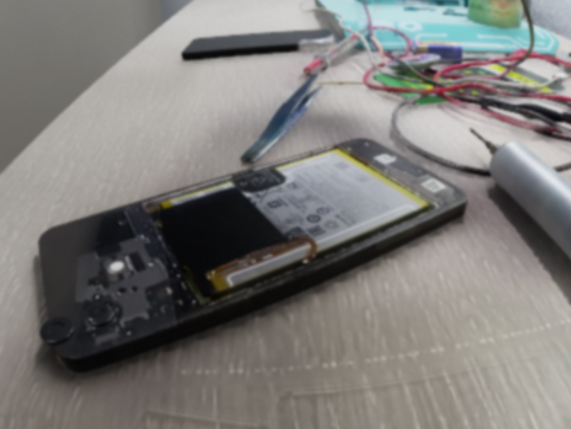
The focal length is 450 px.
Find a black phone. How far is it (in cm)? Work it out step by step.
Pixel: (214, 50)
Edges: (183, 49), (334, 38)
Size in the image = √((334 - 183)² + (49 - 38)²) = 151 px
True size ≈ 15.1 cm
Depth = focal length × true size / size in the image = 450 × 15.1 / 151 = 45.0 cm
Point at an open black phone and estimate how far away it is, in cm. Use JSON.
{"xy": [236, 269], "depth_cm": 14.1}
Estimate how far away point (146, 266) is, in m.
0.143
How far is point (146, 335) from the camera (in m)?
0.117
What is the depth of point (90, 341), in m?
0.114
